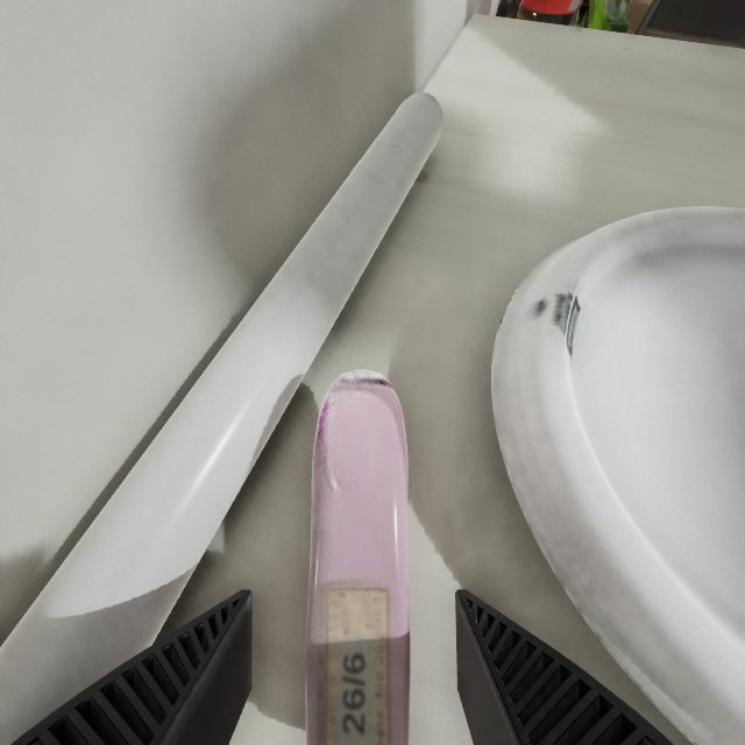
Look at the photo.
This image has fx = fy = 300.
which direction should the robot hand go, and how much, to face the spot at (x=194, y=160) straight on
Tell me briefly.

Slide 6.5 centimetres left and 16.0 centimetres up.

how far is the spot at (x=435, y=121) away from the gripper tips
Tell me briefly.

The gap is 27.4 centimetres.

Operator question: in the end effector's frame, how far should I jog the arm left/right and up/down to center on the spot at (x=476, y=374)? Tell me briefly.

Move 5.6 centimetres right and 7.7 centimetres up.

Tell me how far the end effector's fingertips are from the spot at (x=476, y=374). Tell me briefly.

Approximately 11.0 centimetres.

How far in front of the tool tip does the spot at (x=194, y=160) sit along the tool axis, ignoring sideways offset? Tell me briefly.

Approximately 2.3 centimetres.

